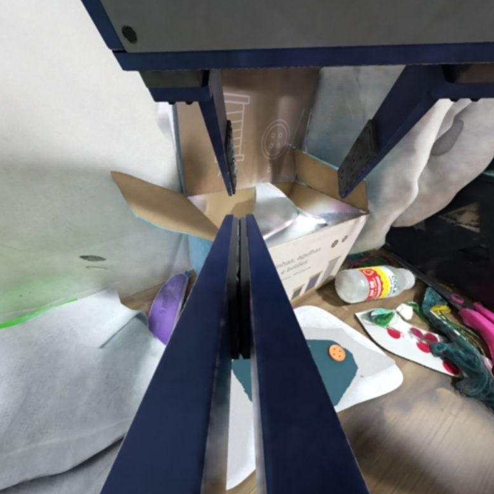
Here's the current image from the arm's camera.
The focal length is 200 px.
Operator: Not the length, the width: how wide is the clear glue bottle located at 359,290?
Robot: 3.6 centimeters
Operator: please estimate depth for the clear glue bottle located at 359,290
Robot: 20.6 centimeters
